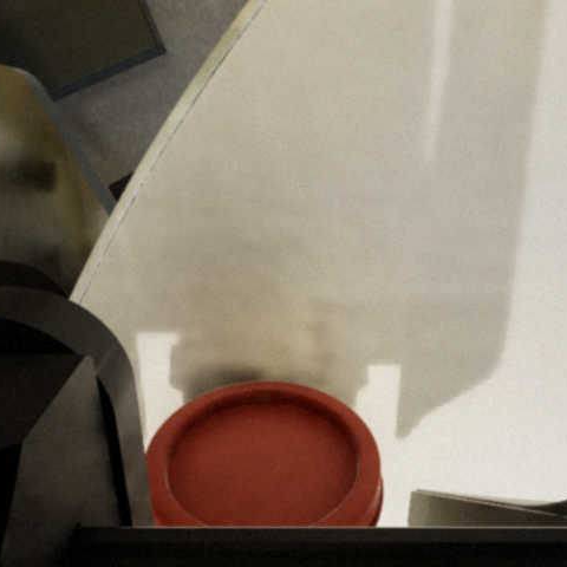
[INFO] gripper move to point (547, 221) (L/R, U/D, F/B) (millimetres; use signs: + is right and up and forward): (76, 68, 32)
[INFO] Euclidean distance to point (216, 419) from fingertips (millimetres): 26
